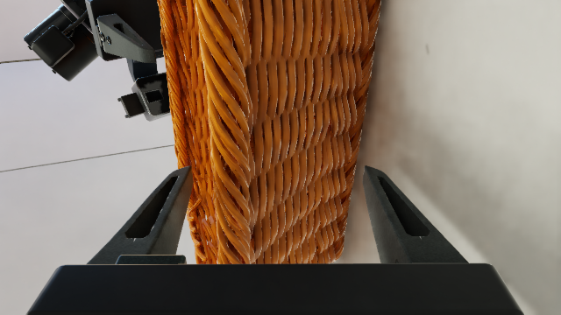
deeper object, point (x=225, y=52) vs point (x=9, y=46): point (x=9, y=46)
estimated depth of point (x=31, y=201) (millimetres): 639
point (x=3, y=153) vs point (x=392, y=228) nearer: point (x=392, y=228)
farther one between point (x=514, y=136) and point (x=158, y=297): point (x=514, y=136)
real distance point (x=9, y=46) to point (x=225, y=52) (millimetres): 1026
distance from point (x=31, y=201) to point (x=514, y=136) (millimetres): 698
